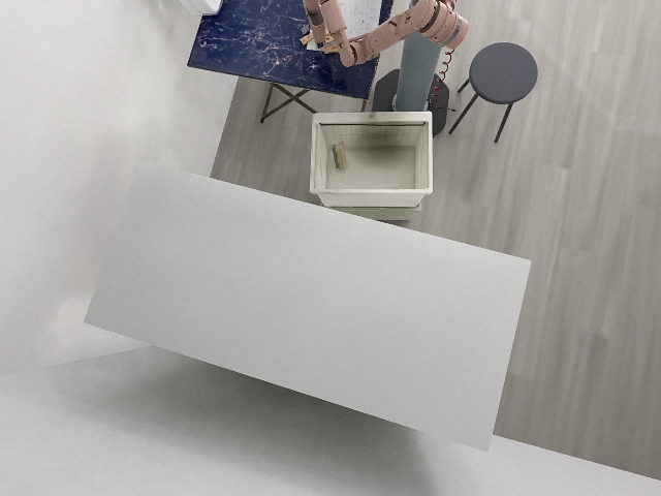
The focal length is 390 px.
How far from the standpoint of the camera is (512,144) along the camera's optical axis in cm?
230.0

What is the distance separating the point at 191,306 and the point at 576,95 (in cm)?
244.3

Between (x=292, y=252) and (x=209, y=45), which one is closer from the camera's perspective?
(x=292, y=252)

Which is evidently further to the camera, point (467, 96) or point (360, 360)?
point (467, 96)

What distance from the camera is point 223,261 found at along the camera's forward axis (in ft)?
3.72

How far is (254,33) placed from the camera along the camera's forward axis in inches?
67.02

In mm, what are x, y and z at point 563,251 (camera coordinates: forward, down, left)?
(2191, 20, -1305)

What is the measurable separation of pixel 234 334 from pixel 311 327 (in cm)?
21.8

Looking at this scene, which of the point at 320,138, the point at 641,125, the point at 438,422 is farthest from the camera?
the point at 641,125

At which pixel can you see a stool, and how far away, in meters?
[512, 64], 1.887 meters

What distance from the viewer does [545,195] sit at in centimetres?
224.2

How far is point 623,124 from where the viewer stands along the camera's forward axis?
2.26 meters

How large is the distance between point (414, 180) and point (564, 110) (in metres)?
1.10

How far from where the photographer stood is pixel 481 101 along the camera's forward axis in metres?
2.35

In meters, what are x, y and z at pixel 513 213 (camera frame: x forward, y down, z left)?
(2.244, -0.199, -1.052)

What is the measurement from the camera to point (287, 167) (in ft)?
7.89

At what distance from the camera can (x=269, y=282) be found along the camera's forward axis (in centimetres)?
111.3

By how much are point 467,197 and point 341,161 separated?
840 millimetres
